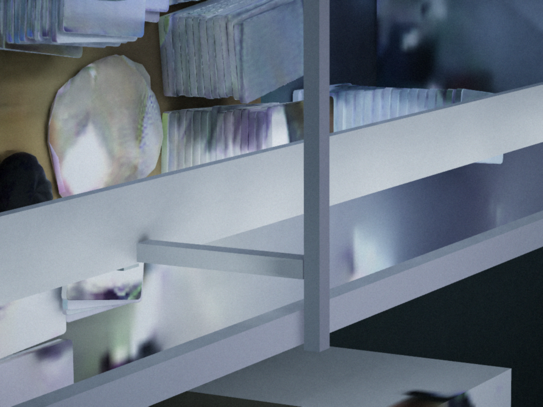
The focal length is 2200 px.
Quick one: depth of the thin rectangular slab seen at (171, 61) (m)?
4.19
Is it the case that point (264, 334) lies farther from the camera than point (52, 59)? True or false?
False
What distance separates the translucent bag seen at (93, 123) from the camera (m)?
3.97
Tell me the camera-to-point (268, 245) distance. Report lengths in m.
4.65
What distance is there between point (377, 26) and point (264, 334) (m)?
2.09
